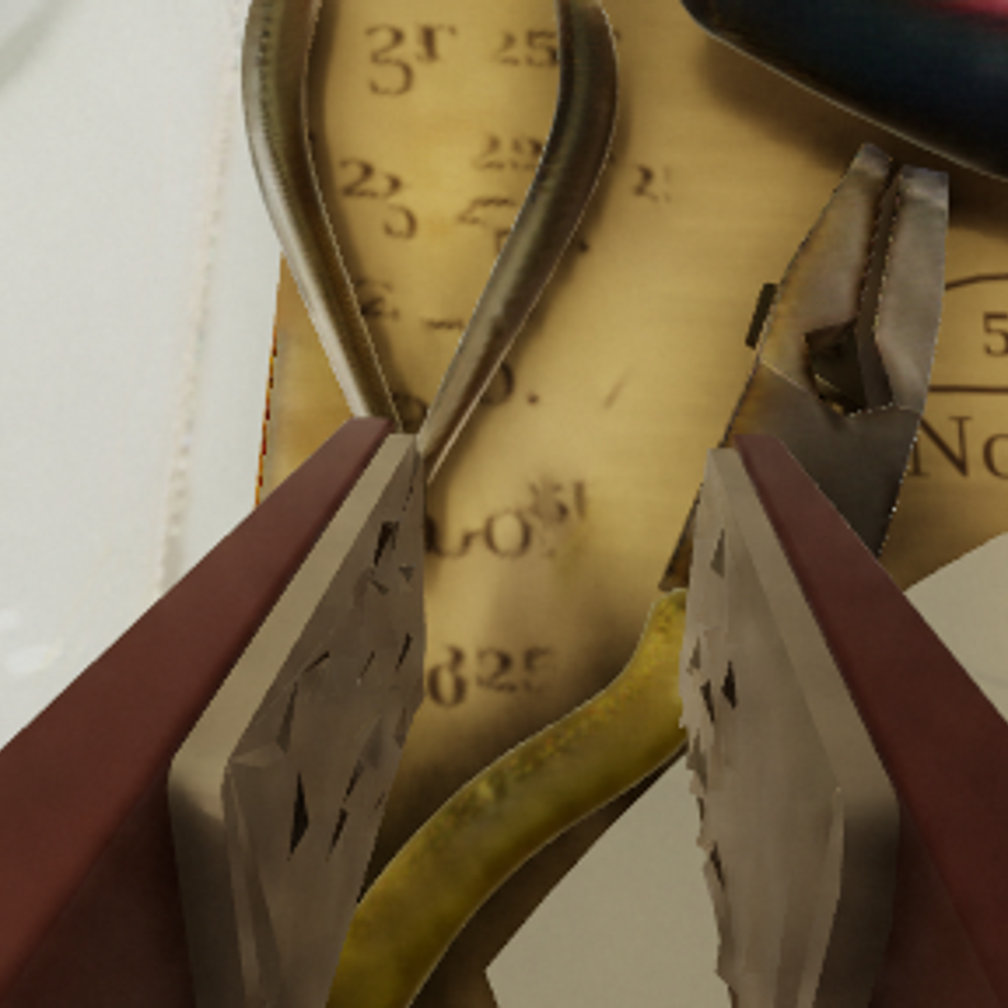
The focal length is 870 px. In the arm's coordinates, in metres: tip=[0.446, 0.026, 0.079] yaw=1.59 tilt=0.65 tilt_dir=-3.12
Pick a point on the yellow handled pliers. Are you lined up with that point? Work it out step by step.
Yellow handled pliers: pixel (887, 379)
Spot straight below the gripper: (560, 614)
Gap right in the image ≈ 0.036 m
Gap up in the image ≈ 0.026 m
Image right, in the arm's axes = (cos(yaw), sin(yaw)) = (cos(1.59), sin(1.59)) = (-0.019, 1.000)
Image up, in the arm's axes = (-sin(yaw), cos(yaw)) = (-1.000, -0.019)
Move = gap right × image right + gap up × image up = 0.036 × (-0.019, 1.000) + 0.026 × (-1.000, -0.019) = (-0.027, 0.036) m
New position = tip + move = (0.446, 0.026) + (-0.027, 0.036) = (0.419, 0.062) m
Distance to move = √((-0.027)² + 0.036²) = 0.045 m
Lined up (within 0.02 m)? 0.045 ≥ 0.02, so no
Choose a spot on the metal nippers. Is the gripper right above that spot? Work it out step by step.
Metal nippers: pixel (582, 57)
Spot straight below the gripper: (560, 614)
Gap right in the image ≈ 0.000 m
Gap up in the image ≈ 0.070 m
Image right, in the arm's axes = (cos(yaw), sin(yaw)) = (cos(1.59), sin(1.59)) = (-0.019, 1.000)
Image up, in the arm's axes = (-sin(yaw), cos(yaw)) = (-1.000, -0.019)
Move = gap right × image right + gap up × image up = 0.000 × (-0.019, 1.000) + 0.070 × (-1.000, -0.019) = (-0.070, -0.001) m
New position = tip + move = (0.446, 0.026) + (-0.070, -0.001) = (0.376, 0.025) m
Distance to move = √((-0.070)² + (-0.001)²) = 0.070 m
Lined up (within 0.02 m)? 0.070 ≥ 0.02, so no
